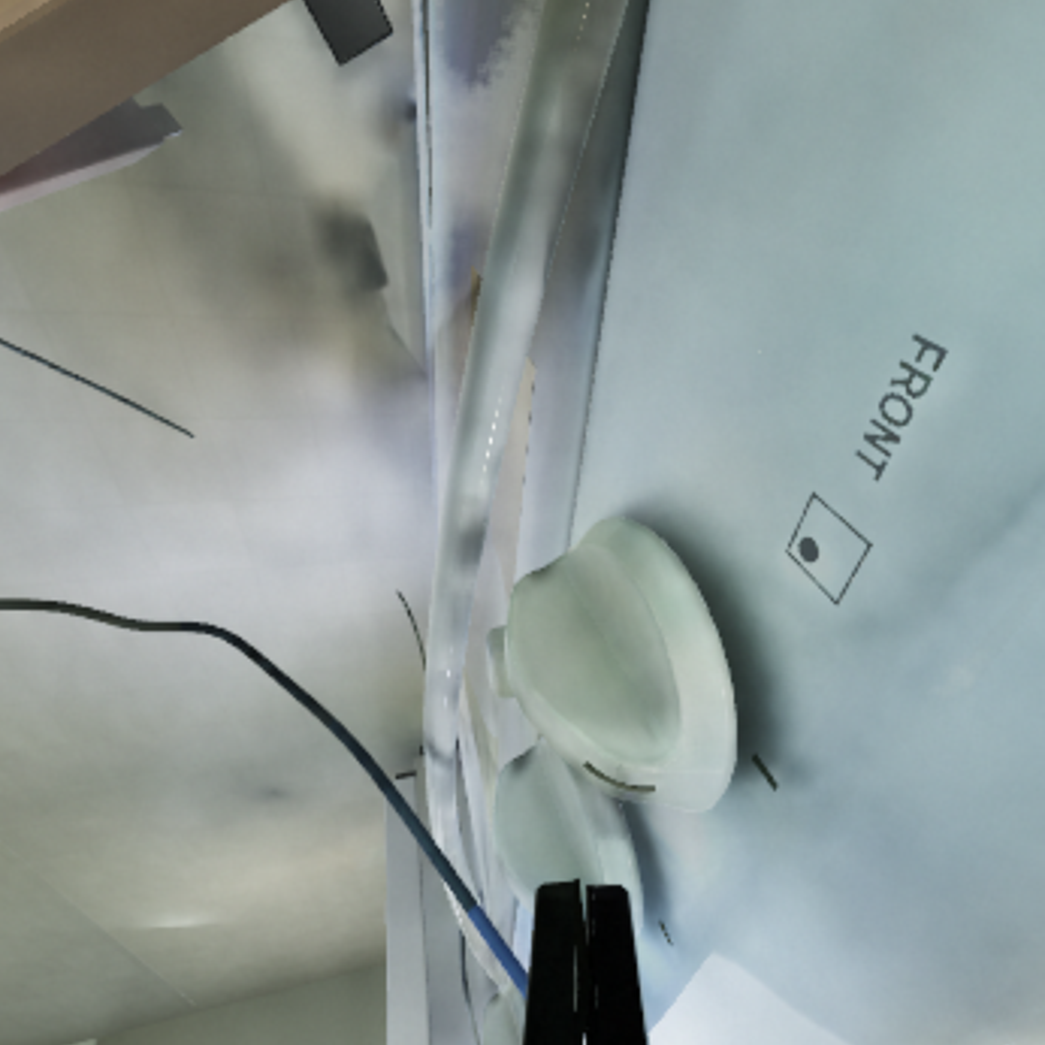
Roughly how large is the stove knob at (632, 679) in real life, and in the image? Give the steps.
Real span ≈ 5.4 cm
Opposite edges: (549, 565), (718, 796)
Span in the image = √((718 − 549)² + (796 − 565)²) = 286 px
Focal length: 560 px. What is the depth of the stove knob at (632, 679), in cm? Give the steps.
Distance = focal length × real span / span in the image = 560 × 5.4 / 286 = 10.6 cm
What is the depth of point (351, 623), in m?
1.210
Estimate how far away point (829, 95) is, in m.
0.062
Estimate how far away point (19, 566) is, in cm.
94.3
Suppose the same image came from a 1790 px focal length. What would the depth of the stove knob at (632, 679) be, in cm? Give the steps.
Distance = focal length × real span / span in the image = 1790 × 5.4 / 286 = 33.8 cm
